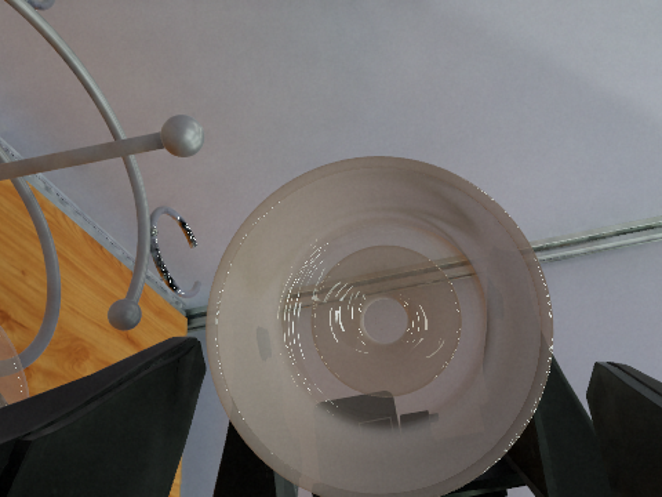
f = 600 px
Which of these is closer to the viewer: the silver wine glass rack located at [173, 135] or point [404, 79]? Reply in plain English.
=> Looking at the silver wine glass rack located at [173, 135] and point [404, 79], what sits nearer the lens is the silver wine glass rack located at [173, 135].
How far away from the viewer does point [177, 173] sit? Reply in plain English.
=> Seen from the camera, point [177, 173] lies at a depth of 27.0 inches.
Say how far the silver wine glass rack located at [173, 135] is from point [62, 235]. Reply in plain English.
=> In the real scene, the silver wine glass rack located at [173, 135] and point [62, 235] are separated by 20.4 inches, point to point.
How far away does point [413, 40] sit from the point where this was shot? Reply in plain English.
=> Point [413, 40] sits 21.6 inches from the camera.
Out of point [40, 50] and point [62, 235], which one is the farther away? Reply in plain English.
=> Between point [40, 50] and point [62, 235], the more distant from the lens is point [62, 235].
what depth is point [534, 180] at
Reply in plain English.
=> From the viewpoint of this photo, point [534, 180] is 29.8 inches away.
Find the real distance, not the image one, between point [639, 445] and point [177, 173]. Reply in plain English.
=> The 3D distance between point [639, 445] and point [177, 173] comes to 24.8 inches.
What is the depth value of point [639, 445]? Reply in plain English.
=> The z-distance from the camera to point [639, 445] is 4.4 inches.
